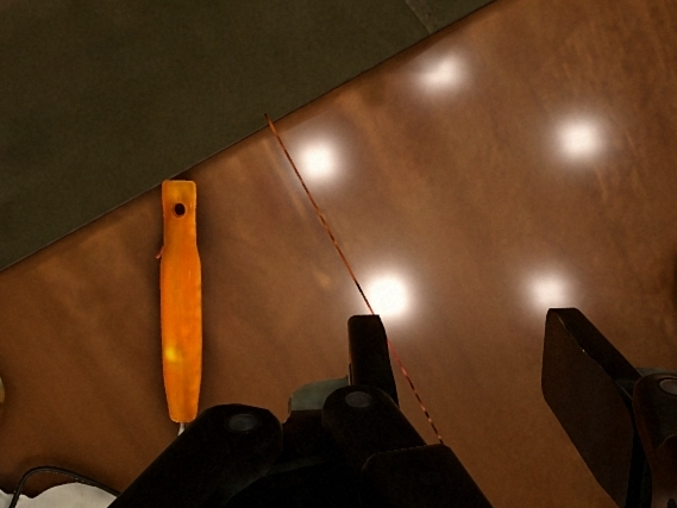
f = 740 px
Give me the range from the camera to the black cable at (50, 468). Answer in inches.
13 in, roughly.
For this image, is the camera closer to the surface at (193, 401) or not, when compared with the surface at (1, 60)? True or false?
true
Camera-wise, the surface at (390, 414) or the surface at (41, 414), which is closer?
Should be the surface at (390, 414).
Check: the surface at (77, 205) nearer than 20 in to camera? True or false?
false
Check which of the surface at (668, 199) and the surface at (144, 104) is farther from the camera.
It would be the surface at (144, 104).
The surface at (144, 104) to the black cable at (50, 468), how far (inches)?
It's about 31 in.
